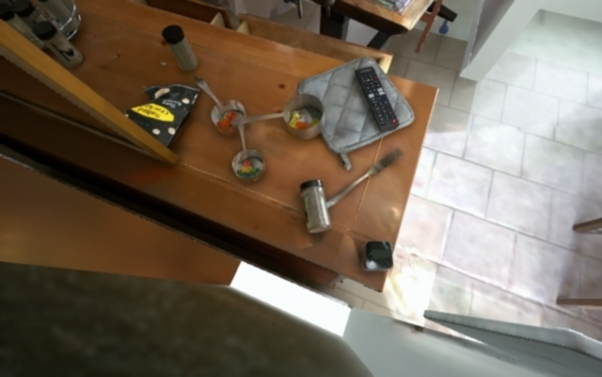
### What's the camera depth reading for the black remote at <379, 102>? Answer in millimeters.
Approximately 571 mm.

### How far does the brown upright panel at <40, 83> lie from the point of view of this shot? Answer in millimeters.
Approximately 375 mm.

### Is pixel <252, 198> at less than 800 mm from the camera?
Yes.

